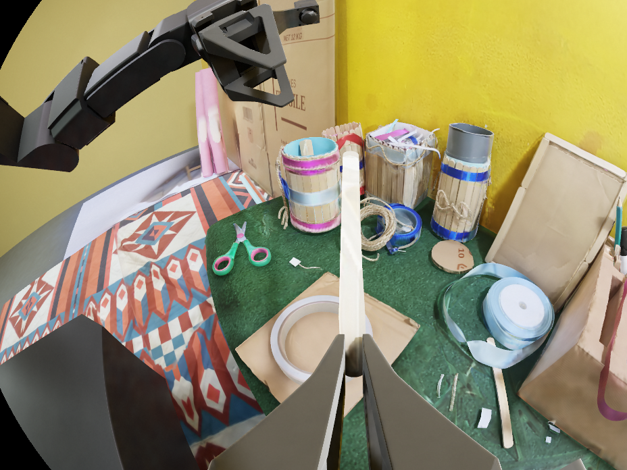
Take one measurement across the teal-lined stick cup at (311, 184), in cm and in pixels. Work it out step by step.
Real size ≈ 8.5 cm
Endpoints: (279, 186), (341, 183)
Size in the image = sqrt((341 - 279)^2 + (186 - 183)^2) = 62 px
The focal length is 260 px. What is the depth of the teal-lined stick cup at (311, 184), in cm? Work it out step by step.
Distance from the camera = focal length * real size / size in the image = 260 * 8.5 / 62 = 35.6 cm
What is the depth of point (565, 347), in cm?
14.0
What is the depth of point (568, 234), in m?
0.23
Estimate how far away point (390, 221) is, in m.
0.34
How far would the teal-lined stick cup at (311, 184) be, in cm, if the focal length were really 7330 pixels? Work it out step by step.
Distance from the camera = focal length * real size / size in the image = 7330 * 8.5 / 62 = 1004.9 cm
